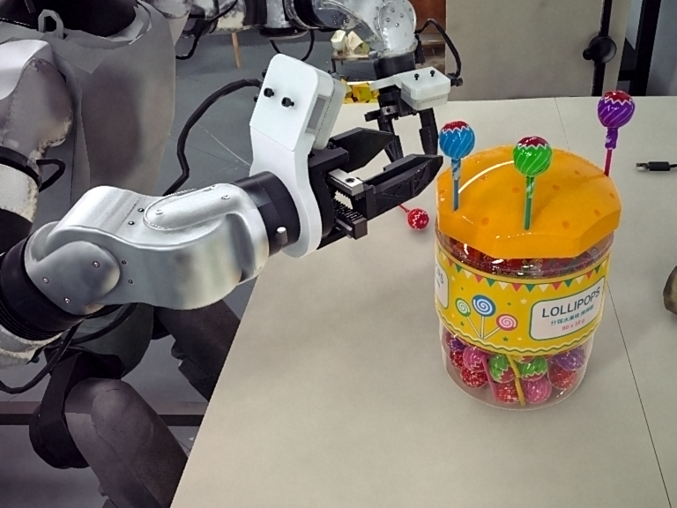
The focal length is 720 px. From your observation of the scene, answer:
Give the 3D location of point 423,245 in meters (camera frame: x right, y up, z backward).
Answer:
(0.104, 0.010, -0.875)

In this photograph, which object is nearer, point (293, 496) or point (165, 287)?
point (165, 287)

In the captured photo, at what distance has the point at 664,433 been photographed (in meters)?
0.611

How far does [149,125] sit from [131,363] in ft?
1.091

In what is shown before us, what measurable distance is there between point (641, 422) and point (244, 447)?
1.143ft

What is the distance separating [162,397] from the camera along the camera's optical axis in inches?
70.36

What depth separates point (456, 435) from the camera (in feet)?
2.062

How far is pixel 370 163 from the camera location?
1.064 m

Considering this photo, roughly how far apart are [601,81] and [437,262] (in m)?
1.087

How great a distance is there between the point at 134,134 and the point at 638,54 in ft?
5.359

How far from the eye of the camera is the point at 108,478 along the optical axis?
798mm

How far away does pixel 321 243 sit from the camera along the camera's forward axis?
459 millimetres

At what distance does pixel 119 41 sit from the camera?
2.157ft

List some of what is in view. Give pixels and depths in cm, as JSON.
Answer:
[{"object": "red lollipop", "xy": [417, 217], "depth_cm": 88.8}, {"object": "green lollipop", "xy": [539, 152], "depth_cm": 48.0}, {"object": "blue lollipop", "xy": [458, 138], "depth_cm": 51.2}, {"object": "purple lollipop", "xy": [617, 105], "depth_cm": 53.3}]

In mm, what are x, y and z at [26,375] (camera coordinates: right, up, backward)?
(-829, -321, -1899)

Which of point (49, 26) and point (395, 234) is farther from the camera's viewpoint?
point (395, 234)

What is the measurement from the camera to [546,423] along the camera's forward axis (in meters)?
0.630

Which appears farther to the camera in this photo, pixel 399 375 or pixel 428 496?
pixel 399 375
